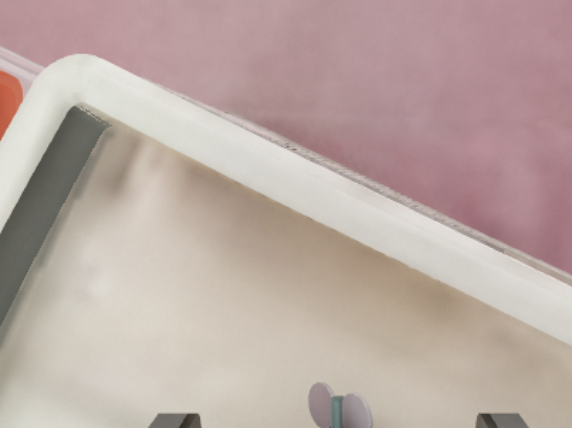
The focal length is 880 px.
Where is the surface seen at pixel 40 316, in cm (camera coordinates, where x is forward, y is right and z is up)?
(17.5, -4.8, -2.0)

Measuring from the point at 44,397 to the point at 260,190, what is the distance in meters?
0.070

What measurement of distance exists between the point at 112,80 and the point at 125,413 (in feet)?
0.220

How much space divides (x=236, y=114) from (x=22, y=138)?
20.6 centimetres

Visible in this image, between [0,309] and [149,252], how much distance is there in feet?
0.098

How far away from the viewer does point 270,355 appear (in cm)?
17.2

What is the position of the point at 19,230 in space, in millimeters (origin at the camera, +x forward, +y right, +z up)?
(162, -48, -3)

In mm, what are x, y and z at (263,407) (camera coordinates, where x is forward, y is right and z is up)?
(173, -4, -38)

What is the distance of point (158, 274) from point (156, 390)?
0.075 ft

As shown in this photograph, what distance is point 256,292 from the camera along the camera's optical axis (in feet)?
0.562

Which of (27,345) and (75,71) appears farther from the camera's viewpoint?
(27,345)

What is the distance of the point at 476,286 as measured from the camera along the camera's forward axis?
0.132 metres

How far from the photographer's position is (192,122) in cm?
14.0

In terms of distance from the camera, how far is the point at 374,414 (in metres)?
0.171

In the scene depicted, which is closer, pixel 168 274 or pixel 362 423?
pixel 362 423

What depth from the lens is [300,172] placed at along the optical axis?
0.135 m

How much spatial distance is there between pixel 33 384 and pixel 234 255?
0.155ft

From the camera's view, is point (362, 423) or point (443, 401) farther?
point (443, 401)

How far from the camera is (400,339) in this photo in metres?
0.170

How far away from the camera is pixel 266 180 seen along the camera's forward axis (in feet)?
0.447

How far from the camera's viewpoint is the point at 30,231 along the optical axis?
0.166 meters
